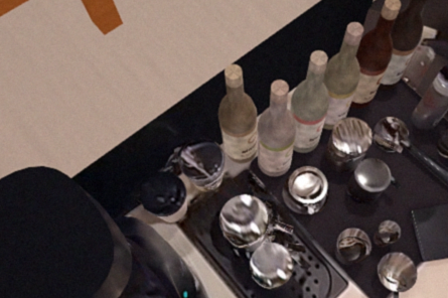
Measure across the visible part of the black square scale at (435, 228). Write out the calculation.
Real size ≈ 10.4 cm
Edges: (430, 206), (444, 259)
Size in the image = sqrt((444 - 430)^2 + (259 - 206)^2) = 55 px
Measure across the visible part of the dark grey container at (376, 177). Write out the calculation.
Real size ≈ 7.1 cm
Edges: (358, 165), (378, 196)
Size in the image = sqrt((378 - 358)^2 + (196 - 165)^2) = 37 px
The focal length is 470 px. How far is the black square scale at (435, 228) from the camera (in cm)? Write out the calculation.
Depth = focal length * real size / size in the image = 470 * 10.4 / 55 = 88.9 cm
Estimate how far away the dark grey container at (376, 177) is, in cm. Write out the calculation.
Depth = focal length * real size / size in the image = 470 * 7.1 / 37 = 90.2 cm
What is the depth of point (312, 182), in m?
0.908
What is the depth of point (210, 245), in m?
0.896
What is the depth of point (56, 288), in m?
0.385
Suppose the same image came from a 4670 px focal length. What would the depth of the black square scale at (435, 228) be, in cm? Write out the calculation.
Depth = focal length * real size / size in the image = 4670 * 10.4 / 55 = 883.1 cm
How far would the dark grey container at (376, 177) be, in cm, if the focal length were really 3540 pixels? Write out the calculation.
Depth = focal length * real size / size in the image = 3540 * 7.1 / 37 = 679.3 cm
